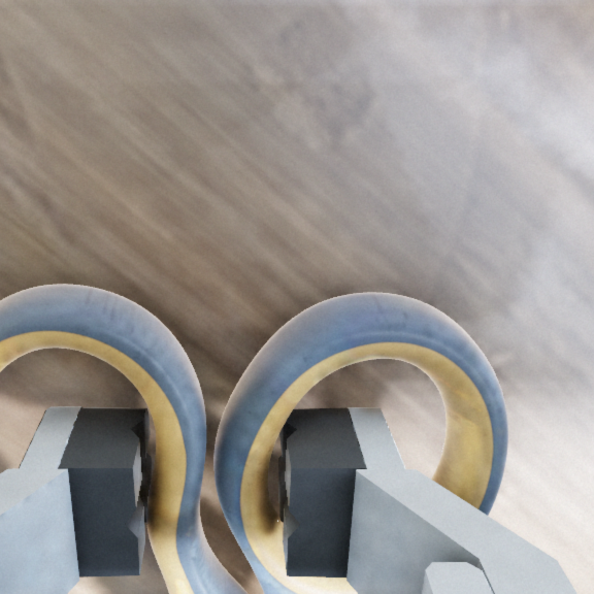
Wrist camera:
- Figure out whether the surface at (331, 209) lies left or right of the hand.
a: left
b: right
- b
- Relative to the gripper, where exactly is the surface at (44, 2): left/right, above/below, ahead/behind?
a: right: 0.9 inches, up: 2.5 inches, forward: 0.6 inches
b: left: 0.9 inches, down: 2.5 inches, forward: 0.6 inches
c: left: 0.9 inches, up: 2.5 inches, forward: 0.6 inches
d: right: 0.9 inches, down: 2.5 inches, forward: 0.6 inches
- c
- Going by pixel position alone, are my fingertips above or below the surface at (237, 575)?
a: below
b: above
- b
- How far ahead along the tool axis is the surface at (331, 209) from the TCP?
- 0.6 inches
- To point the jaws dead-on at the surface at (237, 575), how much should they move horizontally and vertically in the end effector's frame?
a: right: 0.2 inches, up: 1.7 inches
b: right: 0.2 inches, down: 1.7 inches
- b
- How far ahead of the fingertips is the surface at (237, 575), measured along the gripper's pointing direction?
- 0.7 inches
